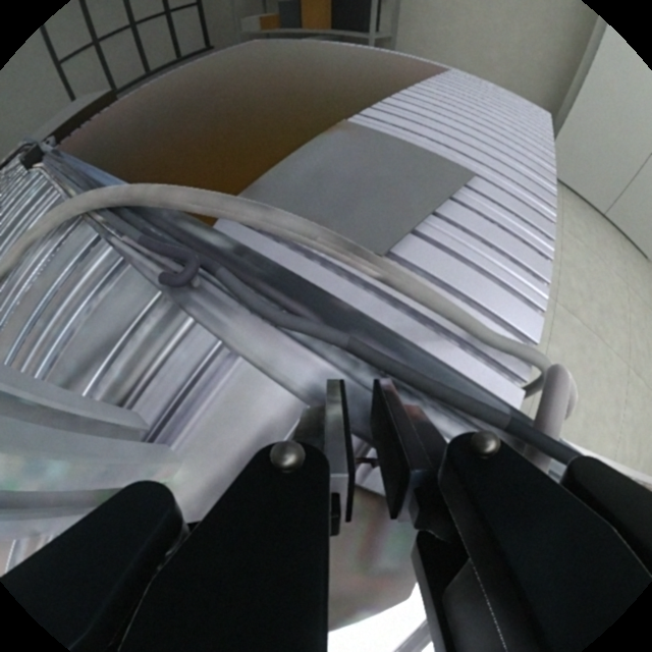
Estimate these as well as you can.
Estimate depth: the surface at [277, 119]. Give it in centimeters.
~34.9 centimeters.
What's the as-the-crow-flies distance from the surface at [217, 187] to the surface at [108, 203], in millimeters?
~180 millimeters.
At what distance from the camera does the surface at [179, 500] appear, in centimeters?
~7.6 centimeters.
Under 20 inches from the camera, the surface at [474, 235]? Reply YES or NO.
YES.
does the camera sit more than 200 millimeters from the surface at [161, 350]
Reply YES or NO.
NO.
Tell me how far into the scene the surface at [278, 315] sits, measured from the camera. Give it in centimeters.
~9.8 centimeters.
